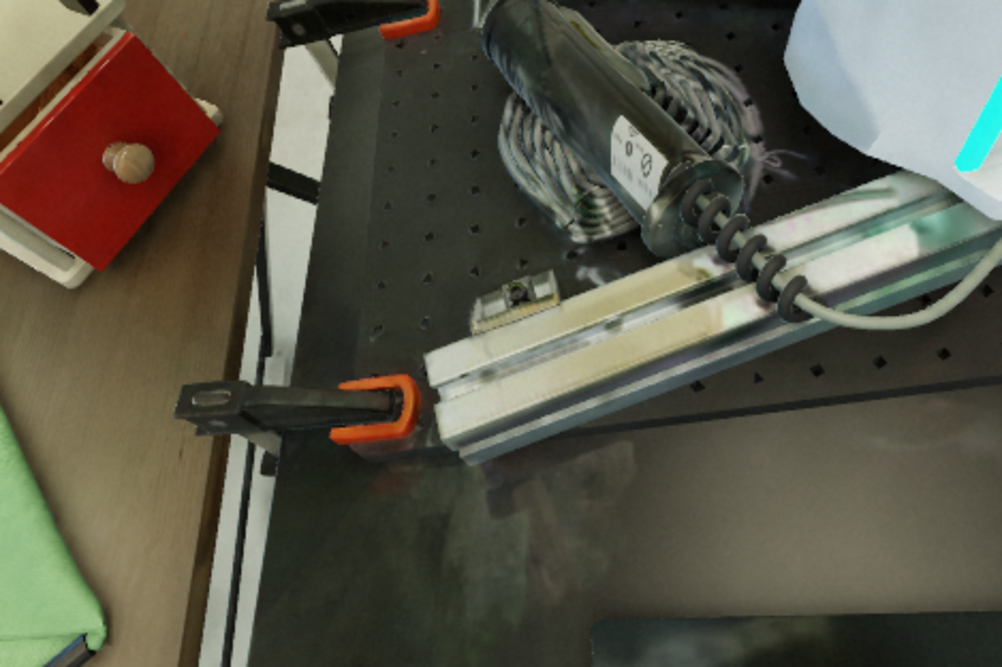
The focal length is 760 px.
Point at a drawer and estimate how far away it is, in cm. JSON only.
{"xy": [135, 150], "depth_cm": 42.5}
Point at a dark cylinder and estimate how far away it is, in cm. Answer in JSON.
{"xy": [560, 84], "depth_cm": 36.9}
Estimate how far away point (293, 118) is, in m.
1.545
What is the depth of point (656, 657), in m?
0.281
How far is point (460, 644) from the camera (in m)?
0.305
